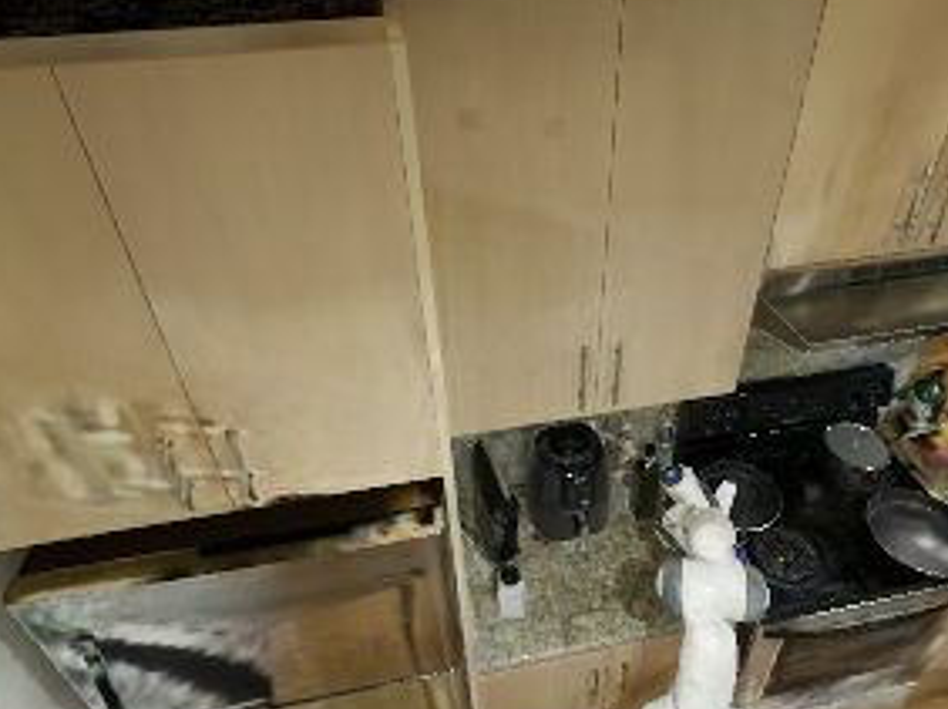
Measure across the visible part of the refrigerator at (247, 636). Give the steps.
True span ~ 73.6 cm
Edge pixels: (61, 668), (456, 602)
Span in the image = sqrt((456 - 61)**2 + (668 - 602)**2) = 400 px
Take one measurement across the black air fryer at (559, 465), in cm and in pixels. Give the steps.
True span ~ 26.4 cm
Edge pixels: (547, 427), (575, 510)
Span in the image = sqrt((575 - 547)**2 + (510 - 427)**2) = 88 px
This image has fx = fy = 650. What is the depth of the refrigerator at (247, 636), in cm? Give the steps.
Distance from the camera = focal length * true span / span in the image = 650 * 73.6 / 400 = 119.6 cm
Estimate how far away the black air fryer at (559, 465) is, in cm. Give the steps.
Distance from the camera = focal length * true span / span in the image = 650 * 26.4 / 88 = 195.0 cm
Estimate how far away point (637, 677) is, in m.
2.085
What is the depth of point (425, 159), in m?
1.267
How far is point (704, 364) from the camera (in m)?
1.740
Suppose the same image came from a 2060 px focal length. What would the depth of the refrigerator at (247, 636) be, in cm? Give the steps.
Distance from the camera = focal length * true span / span in the image = 2060 * 73.6 / 400 = 379.0 cm
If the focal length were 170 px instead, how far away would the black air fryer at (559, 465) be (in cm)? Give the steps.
Distance from the camera = focal length * true span / span in the image = 170 * 26.4 / 88 = 51.0 cm
